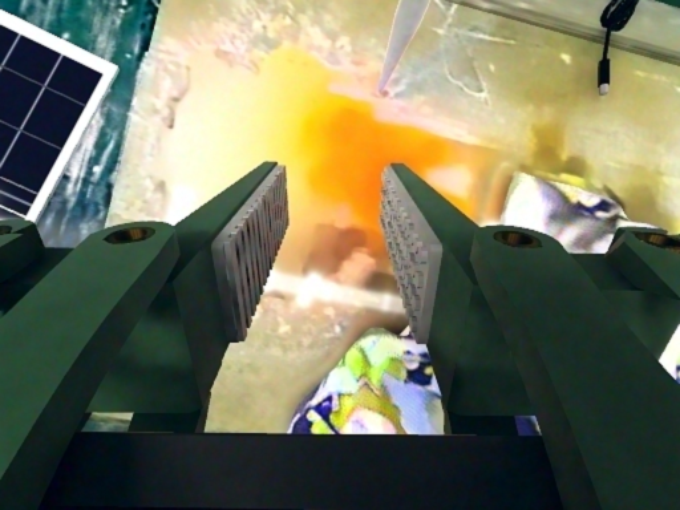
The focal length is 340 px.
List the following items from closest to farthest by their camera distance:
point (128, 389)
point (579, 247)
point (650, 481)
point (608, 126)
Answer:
point (650, 481) → point (128, 389) → point (579, 247) → point (608, 126)

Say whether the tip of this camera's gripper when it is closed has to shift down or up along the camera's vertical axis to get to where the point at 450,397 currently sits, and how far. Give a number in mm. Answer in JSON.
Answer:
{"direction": "down", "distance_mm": 43}

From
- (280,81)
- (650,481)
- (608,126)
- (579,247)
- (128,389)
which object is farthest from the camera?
(608,126)

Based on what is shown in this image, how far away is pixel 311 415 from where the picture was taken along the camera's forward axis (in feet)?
0.711

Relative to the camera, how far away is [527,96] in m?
0.246

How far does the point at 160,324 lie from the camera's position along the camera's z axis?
0.149 feet

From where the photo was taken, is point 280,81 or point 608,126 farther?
point 608,126

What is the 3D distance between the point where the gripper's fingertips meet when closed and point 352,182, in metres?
0.115

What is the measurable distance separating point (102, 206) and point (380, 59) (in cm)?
21.1

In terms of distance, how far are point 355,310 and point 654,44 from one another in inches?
11.75

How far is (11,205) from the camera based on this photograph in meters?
0.208

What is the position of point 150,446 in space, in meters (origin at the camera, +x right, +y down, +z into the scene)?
(-0.013, 0.014, 0.024)

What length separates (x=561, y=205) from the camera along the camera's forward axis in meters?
0.232

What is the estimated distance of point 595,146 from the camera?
0.819ft

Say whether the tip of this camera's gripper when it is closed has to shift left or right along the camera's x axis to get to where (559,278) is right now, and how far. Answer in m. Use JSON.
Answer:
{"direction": "right", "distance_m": 0.026}

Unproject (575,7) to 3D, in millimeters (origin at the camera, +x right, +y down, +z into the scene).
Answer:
(173, -181, 246)

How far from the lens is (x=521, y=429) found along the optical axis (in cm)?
15.4

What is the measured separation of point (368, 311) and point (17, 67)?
27.2 centimetres

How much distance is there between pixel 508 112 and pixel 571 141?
5.3 cm

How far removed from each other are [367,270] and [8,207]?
228 millimetres

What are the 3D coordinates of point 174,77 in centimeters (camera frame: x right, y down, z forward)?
(-10.9, -11.7, 22.1)

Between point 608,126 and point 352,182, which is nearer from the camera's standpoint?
point 352,182

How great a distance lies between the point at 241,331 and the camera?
0.215 feet

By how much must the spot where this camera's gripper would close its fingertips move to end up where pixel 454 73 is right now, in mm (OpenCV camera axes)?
(84, -109, 121)

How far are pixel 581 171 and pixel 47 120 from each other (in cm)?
36.5

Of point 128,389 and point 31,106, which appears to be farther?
point 31,106

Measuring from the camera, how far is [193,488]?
2.2 cm
